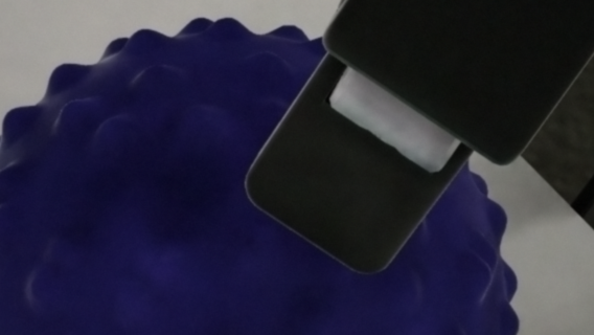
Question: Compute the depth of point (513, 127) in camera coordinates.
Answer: About 47.4 cm

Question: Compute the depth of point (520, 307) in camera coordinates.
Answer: About 83.1 cm

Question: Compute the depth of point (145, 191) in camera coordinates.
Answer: About 56.3 cm

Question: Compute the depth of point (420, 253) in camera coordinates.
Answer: About 56.9 cm

